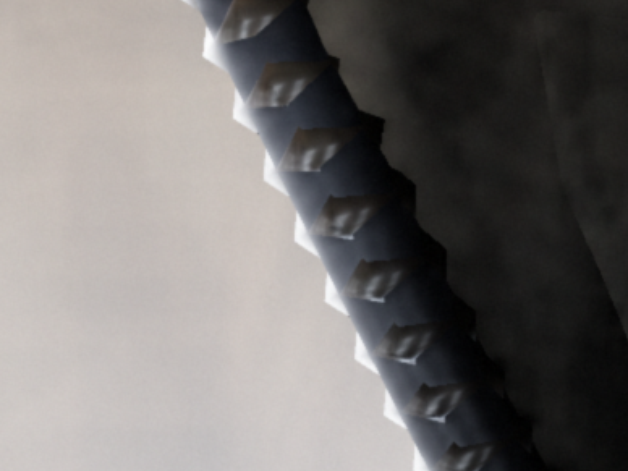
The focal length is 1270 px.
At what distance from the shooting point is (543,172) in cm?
2.7

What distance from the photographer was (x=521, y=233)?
27mm

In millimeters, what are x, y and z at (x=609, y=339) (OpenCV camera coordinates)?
(6, 2, 27)

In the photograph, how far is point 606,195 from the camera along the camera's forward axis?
0.087ft

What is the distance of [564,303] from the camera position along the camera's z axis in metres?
0.027

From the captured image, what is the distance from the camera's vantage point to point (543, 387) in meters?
0.027

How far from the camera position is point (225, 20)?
0.028 meters

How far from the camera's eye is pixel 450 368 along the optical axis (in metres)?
0.027

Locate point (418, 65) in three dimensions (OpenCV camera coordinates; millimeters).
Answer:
(2, -4, 27)

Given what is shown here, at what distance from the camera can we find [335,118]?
2.7cm

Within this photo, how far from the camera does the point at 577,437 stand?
27 millimetres

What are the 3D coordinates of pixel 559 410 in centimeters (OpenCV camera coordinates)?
(0.5, 0.4, 2.7)
